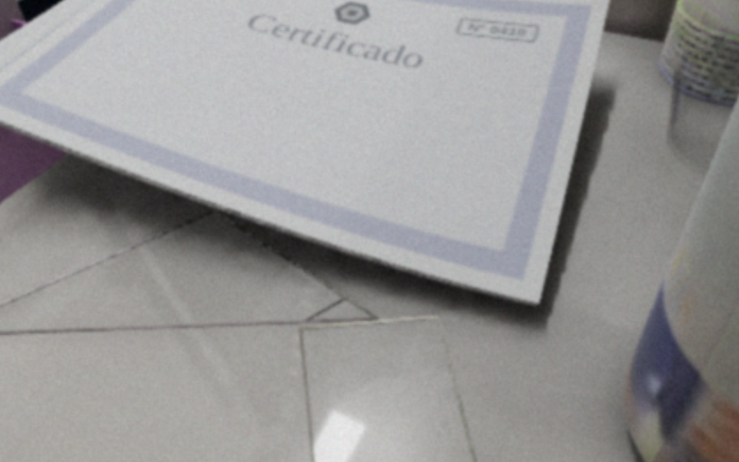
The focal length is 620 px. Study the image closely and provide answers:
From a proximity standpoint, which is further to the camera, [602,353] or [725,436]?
[602,353]

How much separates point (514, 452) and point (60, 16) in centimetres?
33.0

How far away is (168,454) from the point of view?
23.9cm

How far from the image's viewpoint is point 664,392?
196 millimetres

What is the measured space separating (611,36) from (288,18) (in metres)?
0.235

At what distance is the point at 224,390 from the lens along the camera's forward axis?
25.5 cm

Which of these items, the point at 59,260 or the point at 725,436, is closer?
the point at 725,436

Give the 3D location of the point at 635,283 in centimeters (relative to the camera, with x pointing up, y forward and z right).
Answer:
(-2.3, 28.1, 12.0)

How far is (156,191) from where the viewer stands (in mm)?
339

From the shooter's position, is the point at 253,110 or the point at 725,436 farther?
the point at 253,110

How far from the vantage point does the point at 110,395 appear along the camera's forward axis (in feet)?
0.841

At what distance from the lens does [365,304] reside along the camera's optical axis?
0.281 m

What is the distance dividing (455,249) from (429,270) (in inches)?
0.63

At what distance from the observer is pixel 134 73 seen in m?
0.331

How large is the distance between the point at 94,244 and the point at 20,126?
0.065m

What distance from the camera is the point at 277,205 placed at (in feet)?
0.932

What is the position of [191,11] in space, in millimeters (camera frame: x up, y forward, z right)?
(134, 372, -108)
